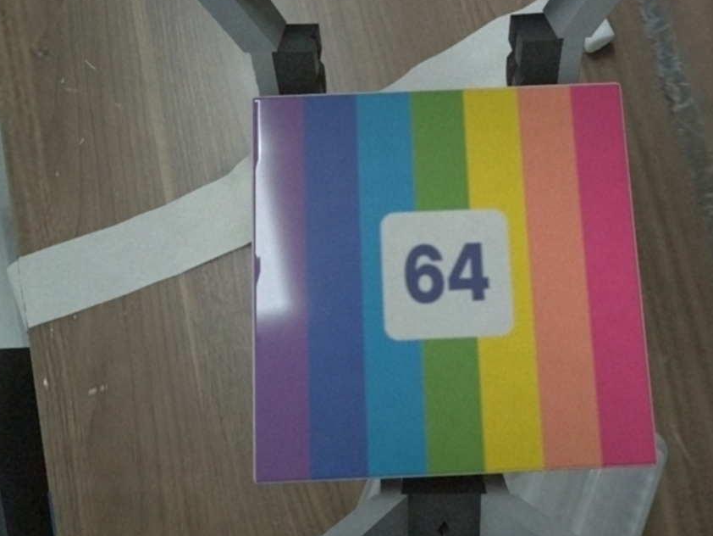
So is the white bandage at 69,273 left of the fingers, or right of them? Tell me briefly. The white bandage at 69,273 lies to the gripper's left.
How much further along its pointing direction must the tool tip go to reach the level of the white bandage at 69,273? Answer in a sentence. The along-axis distance from the fingertips to the white bandage at 69,273 works out to 9.9 in.
